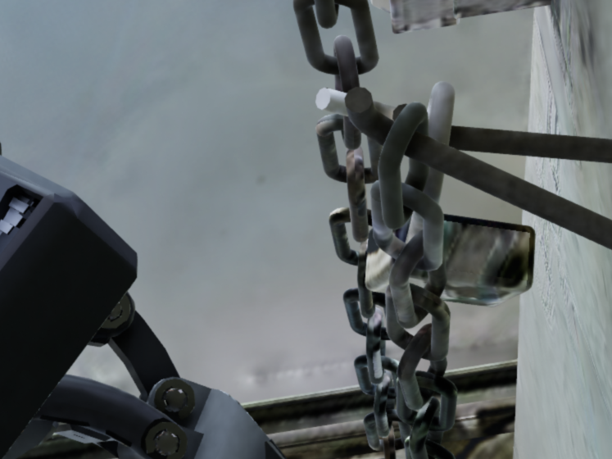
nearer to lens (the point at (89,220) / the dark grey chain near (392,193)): the point at (89,220)
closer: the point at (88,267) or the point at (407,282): the point at (88,267)
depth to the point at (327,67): 66.4 cm
